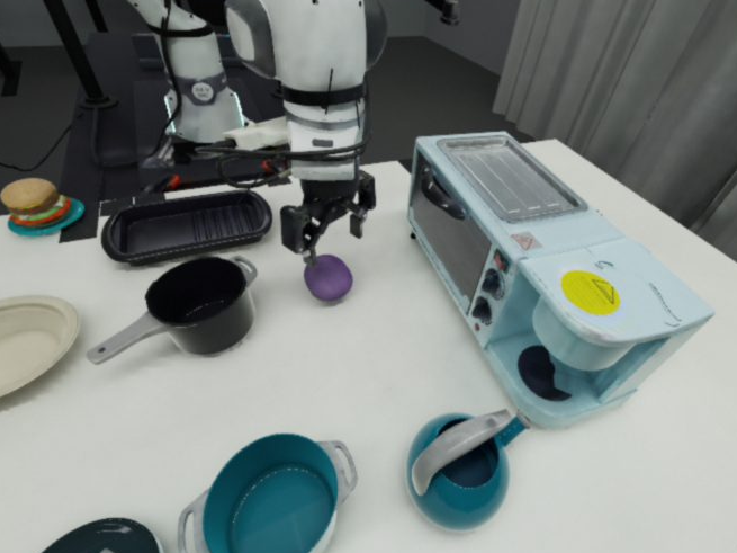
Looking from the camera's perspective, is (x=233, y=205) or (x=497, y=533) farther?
(x=233, y=205)

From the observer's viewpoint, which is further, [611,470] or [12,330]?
[12,330]

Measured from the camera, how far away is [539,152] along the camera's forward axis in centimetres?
103.3

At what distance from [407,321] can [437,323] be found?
0.047m

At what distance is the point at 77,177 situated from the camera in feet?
3.026

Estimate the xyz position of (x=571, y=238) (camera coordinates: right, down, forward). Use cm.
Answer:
(26.3, -4.9, 44.4)

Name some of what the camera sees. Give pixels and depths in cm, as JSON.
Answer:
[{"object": "light blue toaster oven", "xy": [519, 296], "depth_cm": 45.8}, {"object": "grey griddle tray", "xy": [518, 188], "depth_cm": 53.1}, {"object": "black ridged baking tray", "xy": [125, 235], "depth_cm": 72.1}, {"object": "teal pot", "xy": [244, 517], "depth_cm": 42.9}, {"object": "black saucepan", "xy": [217, 294], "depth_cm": 62.3}, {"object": "teal kettle", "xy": [464, 460], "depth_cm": 45.8}]

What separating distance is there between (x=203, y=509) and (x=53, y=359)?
0.289 meters

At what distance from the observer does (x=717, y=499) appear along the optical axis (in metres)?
0.416

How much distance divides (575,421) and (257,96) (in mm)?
1280

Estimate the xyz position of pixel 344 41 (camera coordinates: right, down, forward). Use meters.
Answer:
(-0.016, -0.216, 0.347)

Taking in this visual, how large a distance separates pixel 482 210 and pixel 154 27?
0.739 meters

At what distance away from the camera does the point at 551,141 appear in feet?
3.579

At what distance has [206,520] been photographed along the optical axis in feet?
1.188

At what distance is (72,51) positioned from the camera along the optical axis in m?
1.060

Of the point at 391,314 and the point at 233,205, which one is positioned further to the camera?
the point at 233,205

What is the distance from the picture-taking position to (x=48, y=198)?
715mm

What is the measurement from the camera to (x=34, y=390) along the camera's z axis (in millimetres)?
534
